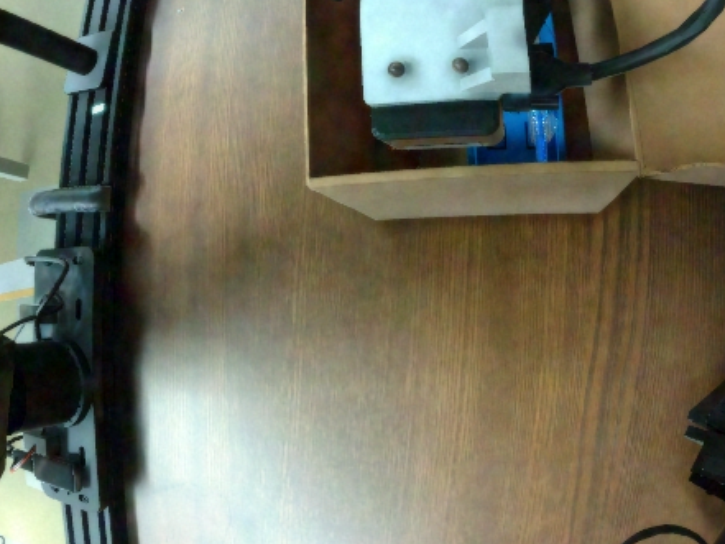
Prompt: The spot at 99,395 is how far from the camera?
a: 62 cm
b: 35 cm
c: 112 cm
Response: b

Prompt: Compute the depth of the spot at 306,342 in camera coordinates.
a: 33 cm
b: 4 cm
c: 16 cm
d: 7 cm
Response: a

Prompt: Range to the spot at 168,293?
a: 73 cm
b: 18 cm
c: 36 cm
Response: c

